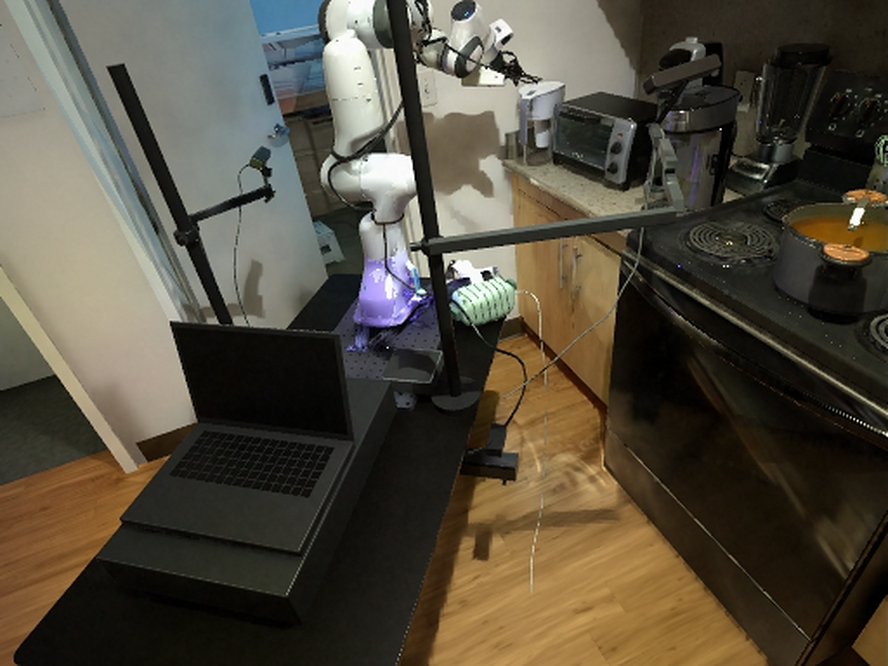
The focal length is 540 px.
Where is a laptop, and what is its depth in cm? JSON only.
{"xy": [280, 457], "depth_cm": 98.3}
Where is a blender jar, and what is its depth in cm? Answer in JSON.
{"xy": [786, 117], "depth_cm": 146.2}
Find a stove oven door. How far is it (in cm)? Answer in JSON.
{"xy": [769, 444], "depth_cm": 114.1}
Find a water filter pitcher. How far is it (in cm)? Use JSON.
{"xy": [535, 113], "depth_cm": 189.9}
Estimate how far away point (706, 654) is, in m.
1.405
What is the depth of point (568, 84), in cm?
206.3
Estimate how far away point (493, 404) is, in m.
2.252
